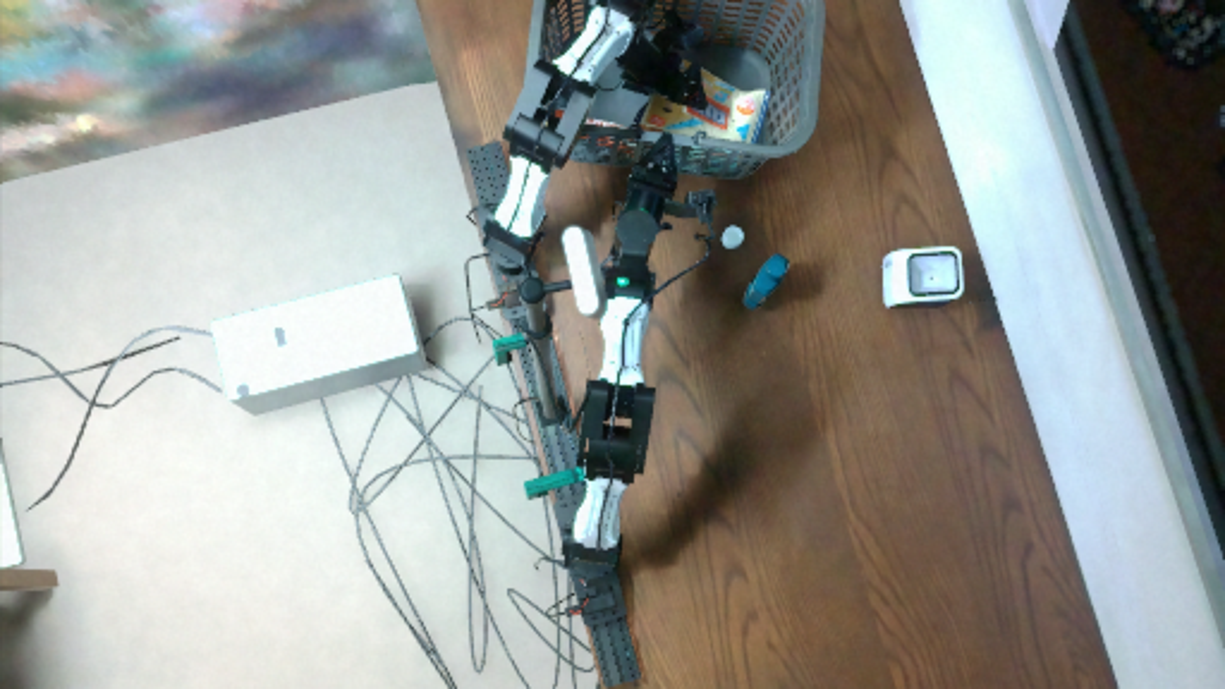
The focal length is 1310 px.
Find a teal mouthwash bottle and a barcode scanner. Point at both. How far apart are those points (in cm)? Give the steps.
Teal mouthwash bottle: at (759, 297), depth ≈ 208.5 cm
Barcode scanner: at (931, 276), depth ≈ 215.9 cm
Difference in the image plane ≈ 29.5 cm
Depth difference = 215.9 - 208.5 = 7.4 cm
Distance = √(difference in the image plane² + depth difference²) = √(29.5² + 7.4²) = 30.4 cm
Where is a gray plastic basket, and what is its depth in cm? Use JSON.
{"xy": [728, 58], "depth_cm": 222.0}
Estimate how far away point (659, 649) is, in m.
2.064
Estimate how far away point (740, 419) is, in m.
2.138
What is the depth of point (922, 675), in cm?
208.2
